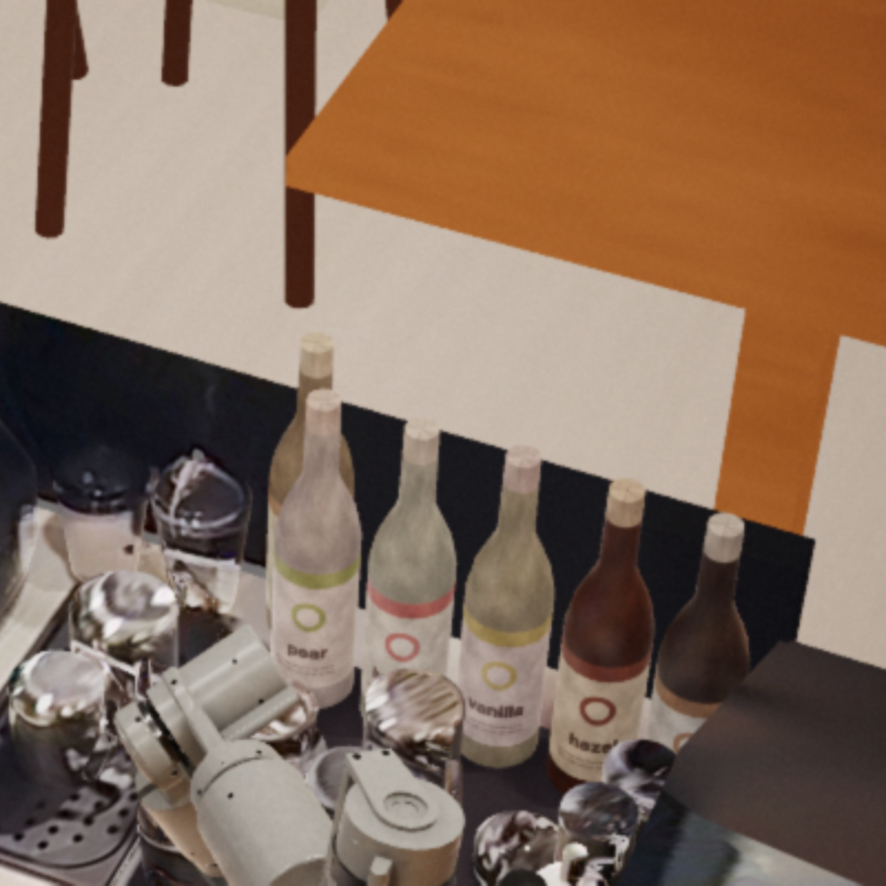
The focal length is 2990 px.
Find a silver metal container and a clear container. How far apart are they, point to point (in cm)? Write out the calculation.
Silver metal container: pixel (67, 712), depth ≈ 229.1 cm
Clear container: pixel (204, 503), depth ≈ 242.2 cm
Difference in the image plane ≈ 18.9 cm
Depth difference = 242.2 - 229.1 = 13.1 cm
Straight-line distance = √(difference in the image plane² + depth difference²) = √(18.9² + 13.1²) = 23.0 cm
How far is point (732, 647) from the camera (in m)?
2.186
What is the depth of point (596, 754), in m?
2.295
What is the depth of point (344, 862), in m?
1.600
